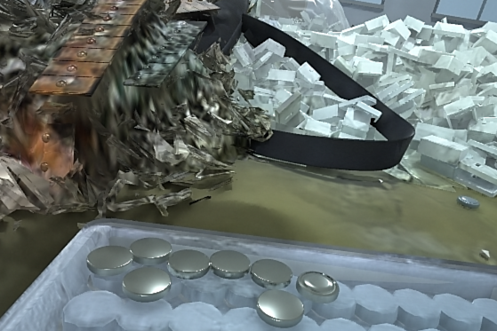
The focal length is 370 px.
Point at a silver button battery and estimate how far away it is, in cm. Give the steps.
Pixel: (278, 315)
Edge pixels: (257, 301), (302, 316)
Size in pixels = √((302 − 257)² + (316 − 301)²) = 47 px
True size ≈ 1.1 cm
Distance from the camera = focal length × true size / size in pixels = 370 × 1.1 / 47 = 8.7 cm
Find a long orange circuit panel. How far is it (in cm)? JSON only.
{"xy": [81, 68], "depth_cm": 13.5}
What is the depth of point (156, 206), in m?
0.151
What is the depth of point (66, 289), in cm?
8.7
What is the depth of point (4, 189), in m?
0.125
